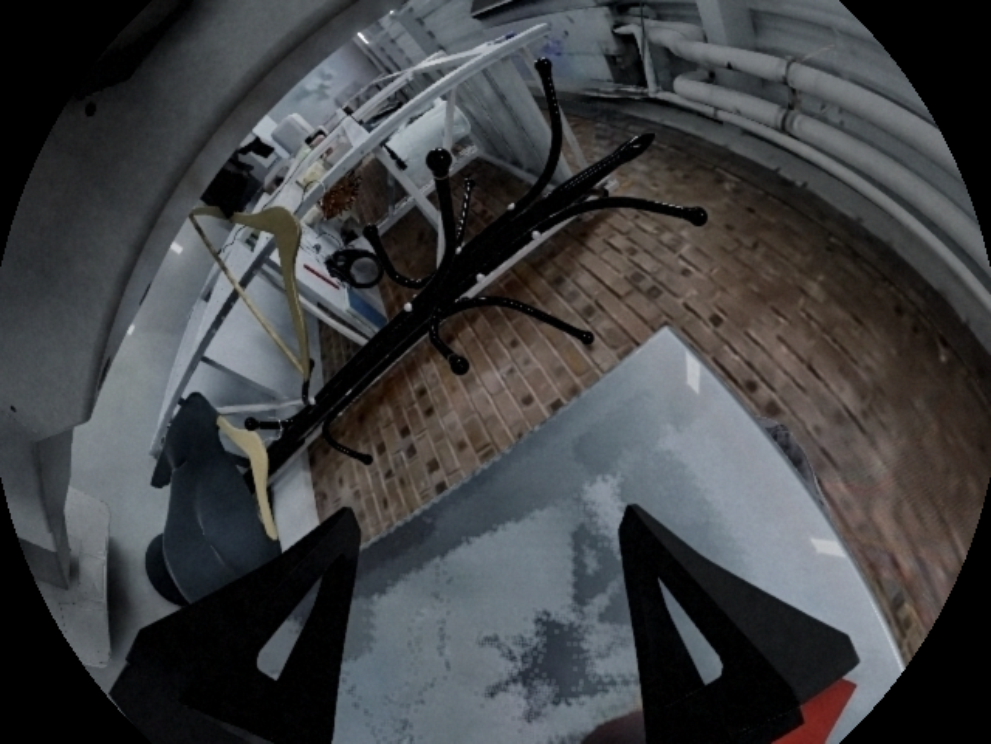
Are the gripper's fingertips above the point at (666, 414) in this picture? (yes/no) No.
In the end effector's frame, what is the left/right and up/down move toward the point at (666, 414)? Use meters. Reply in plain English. In the tool frame, pointing the fingers straight at the point at (666, 414) calls for a shift of 0.099 m right and 0.016 m down.
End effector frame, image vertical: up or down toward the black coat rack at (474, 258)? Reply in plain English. Shift up, then it points at the black coat rack at (474, 258).
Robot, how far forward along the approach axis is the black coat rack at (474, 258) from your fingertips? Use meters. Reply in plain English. About 0.397 m, forward only.
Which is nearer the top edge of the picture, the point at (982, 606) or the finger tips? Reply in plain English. The finger tips are nearer the top of the picture than the point at (982, 606).
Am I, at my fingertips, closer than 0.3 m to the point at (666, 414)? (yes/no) yes
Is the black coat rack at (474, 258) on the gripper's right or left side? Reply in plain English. Left, as far as I can tell.
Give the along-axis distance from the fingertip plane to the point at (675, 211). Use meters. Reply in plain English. Around 0.293 m forward.
